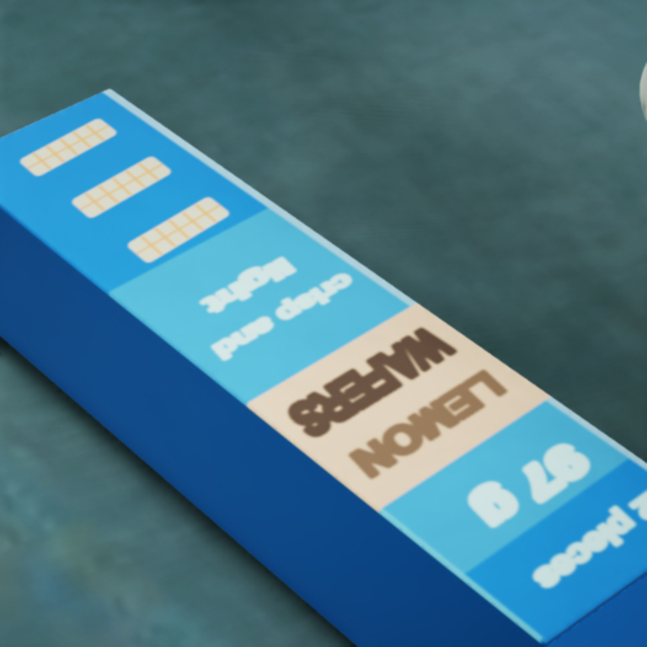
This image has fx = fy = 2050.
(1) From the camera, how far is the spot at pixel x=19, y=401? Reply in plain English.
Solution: The camera is 51.6 cm from the spot at pixel x=19, y=401.
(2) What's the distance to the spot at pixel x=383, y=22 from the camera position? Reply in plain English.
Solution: I'd estimate 65.2 cm.
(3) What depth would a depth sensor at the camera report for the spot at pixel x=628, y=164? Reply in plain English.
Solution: The camera is 59.5 cm from the spot at pixel x=628, y=164.
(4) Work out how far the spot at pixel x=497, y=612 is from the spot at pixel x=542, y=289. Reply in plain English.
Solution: Close to 16.5 cm.
